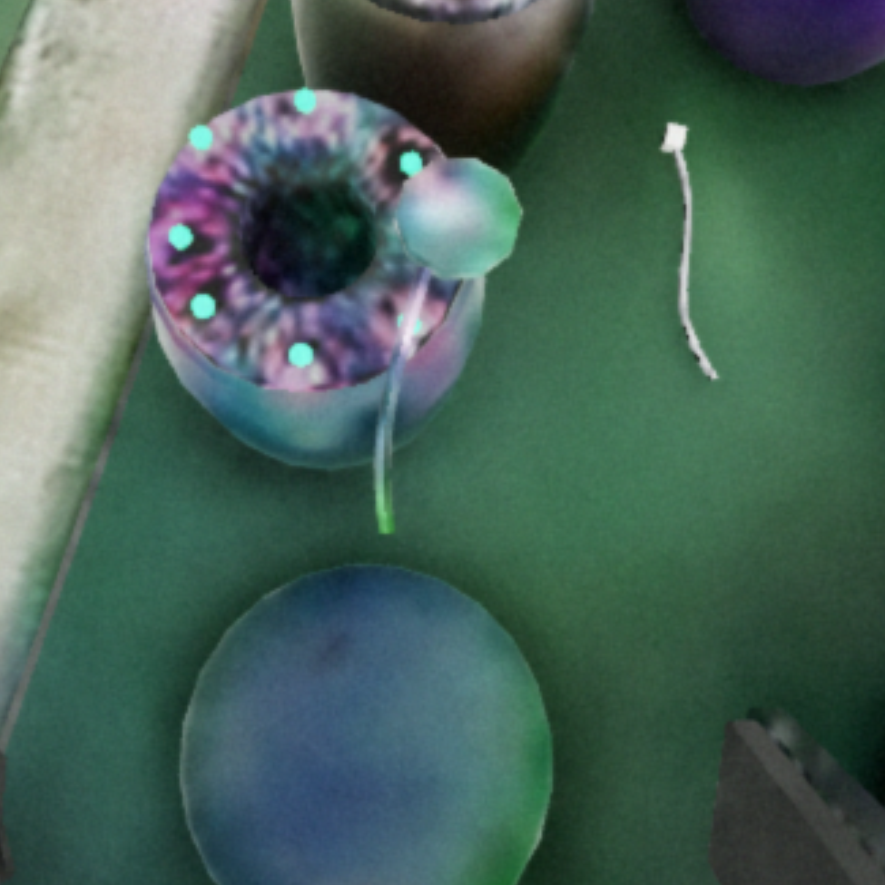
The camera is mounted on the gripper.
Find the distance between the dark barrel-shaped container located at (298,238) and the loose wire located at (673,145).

About 3.5in

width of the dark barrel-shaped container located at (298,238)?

About 1.9in

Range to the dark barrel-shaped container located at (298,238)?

About 4.1in

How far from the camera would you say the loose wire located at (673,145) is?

About 5.7in

